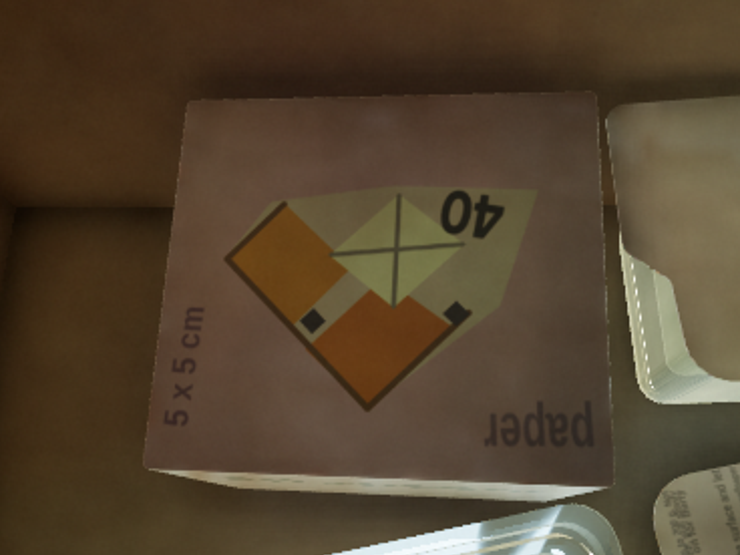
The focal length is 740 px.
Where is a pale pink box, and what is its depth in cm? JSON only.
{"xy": [284, 284], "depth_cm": 10.3}
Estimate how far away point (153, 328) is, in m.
0.16
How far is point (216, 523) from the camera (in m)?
0.15
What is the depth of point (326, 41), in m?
0.11
